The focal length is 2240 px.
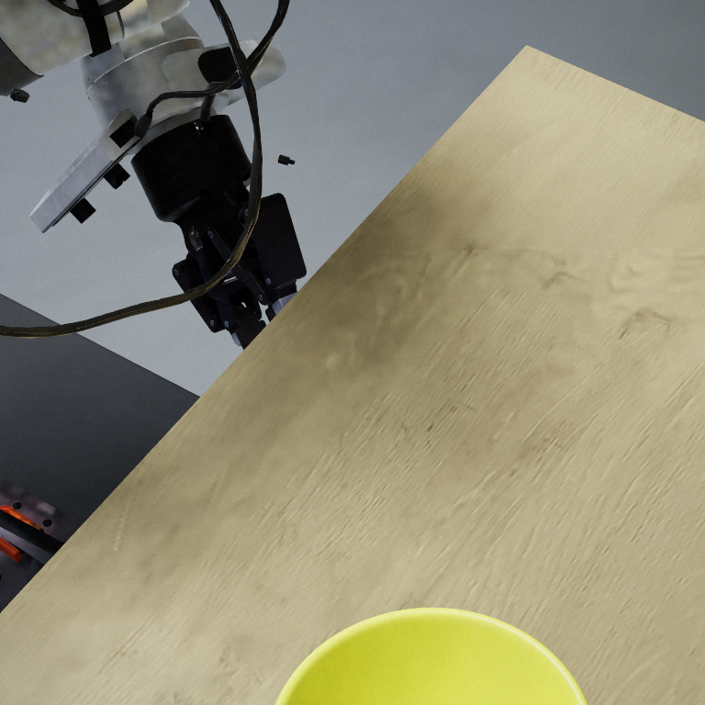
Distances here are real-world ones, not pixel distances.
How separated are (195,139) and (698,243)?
0.34 meters

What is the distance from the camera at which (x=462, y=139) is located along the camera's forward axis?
5.033ft

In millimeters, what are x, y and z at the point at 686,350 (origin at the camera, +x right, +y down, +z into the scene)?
(210, -1, 1407)

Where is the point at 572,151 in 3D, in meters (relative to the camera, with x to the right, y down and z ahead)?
(0.150, -0.137, 1.524)

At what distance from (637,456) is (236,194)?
33.8 centimetres

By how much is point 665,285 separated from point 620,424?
0.12 metres

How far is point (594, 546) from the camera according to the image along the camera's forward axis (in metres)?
1.31

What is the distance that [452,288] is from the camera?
1446 mm

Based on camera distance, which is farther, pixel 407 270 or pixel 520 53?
pixel 520 53

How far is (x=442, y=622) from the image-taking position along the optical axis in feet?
3.93

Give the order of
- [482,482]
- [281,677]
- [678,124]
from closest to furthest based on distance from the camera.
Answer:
[281,677] < [482,482] < [678,124]

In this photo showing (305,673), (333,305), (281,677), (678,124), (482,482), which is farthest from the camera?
(678,124)

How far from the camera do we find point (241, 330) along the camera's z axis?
1544 mm

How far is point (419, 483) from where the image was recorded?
134.7cm

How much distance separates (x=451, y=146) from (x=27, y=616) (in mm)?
455

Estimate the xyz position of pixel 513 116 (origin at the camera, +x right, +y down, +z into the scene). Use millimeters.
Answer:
(111, -164, 1547)

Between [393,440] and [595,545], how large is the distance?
143 millimetres

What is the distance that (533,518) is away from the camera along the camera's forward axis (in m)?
1.33

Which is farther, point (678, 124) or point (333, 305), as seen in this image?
point (678, 124)

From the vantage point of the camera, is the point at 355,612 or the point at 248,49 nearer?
the point at 355,612

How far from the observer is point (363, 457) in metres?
1.36

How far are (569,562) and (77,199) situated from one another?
42.8 centimetres

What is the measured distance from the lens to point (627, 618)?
4.202ft
